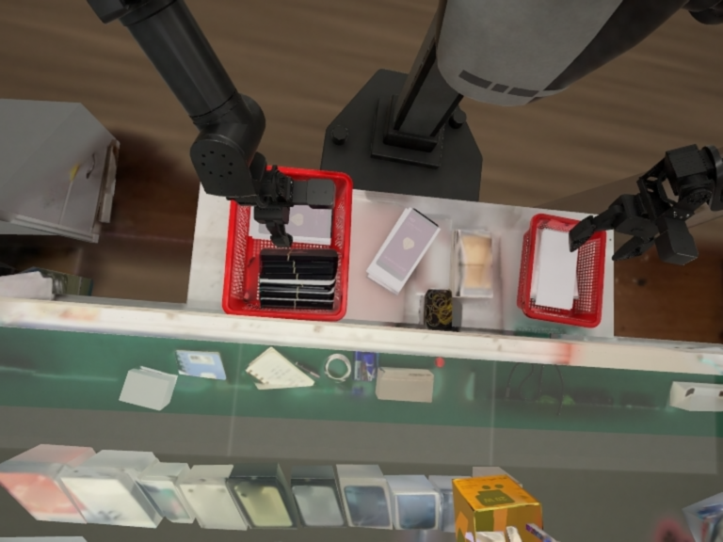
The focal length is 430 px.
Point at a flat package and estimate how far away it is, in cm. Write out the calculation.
Position in the image: (416, 239)
Edge pixels: (384, 279), (425, 218)
Apparent span = √((425 − 384)² + (279 − 218)²) = 73 px
Real span ≈ 17.3 cm
Depth = focal length × real span ÷ apparent span = 430 × 17.3 ÷ 73 = 101.9 cm
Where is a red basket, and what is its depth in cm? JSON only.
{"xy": [574, 313], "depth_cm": 103.3}
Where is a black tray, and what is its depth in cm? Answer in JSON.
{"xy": [435, 317], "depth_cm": 97.8}
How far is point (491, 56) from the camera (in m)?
0.619
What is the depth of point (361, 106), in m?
1.514
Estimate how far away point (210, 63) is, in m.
0.532
